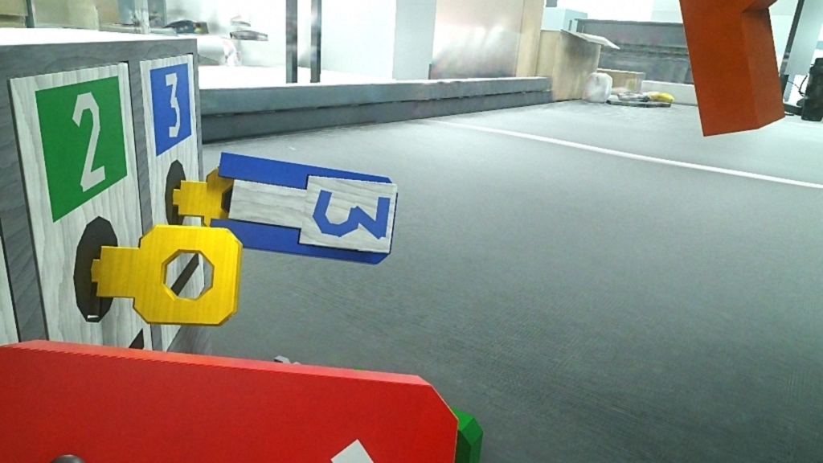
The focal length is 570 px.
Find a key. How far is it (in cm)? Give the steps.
Position in the image: (152, 259)
Edges: (163, 324), (168, 225)
Apparent span = √((168 - 163)² + (324 - 225)²) = 99 px
Actual span ≈ 2.6 cm
Depth = focal length × actual span / apparent span = 570 × 2.6 / 99 = 15.0 cm
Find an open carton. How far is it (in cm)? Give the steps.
Position in the image: (558, 64)
Edges: (571, 100), (580, 32)
Apparent span = √((580 - 571)² + (100 - 32)²) = 69 px
Actual span ≈ 24.6 cm
Depth = focal length × actual span / apparent span = 570 × 24.6 / 69 = 203.2 cm
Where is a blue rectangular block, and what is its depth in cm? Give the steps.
Position in the image: (298, 213)
Edges: (225, 198), (393, 224)
Apparent span = √((393 - 225)² + (224 - 198)²) = 170 px
Actual span ≈ 6.6 cm
Depth = focal length × actual span / apparent span = 570 × 6.6 / 170 = 22.1 cm
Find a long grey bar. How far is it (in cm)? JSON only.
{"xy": [241, 132], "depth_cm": 95.8}
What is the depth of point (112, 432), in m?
0.08
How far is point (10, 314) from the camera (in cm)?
11.0
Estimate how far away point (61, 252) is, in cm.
12.8
